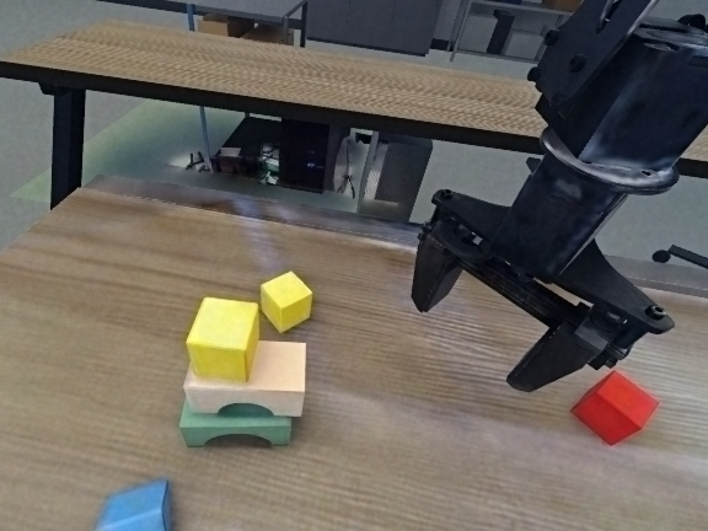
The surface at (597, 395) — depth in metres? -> 0.256 m
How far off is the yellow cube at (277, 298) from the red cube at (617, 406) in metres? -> 0.233 m
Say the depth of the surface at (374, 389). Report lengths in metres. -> 0.260 m
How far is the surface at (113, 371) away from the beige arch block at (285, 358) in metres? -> 0.133 m
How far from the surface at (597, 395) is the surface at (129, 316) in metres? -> 0.335 m
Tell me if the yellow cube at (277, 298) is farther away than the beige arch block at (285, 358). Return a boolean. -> True
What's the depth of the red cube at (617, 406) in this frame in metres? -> 0.251 m
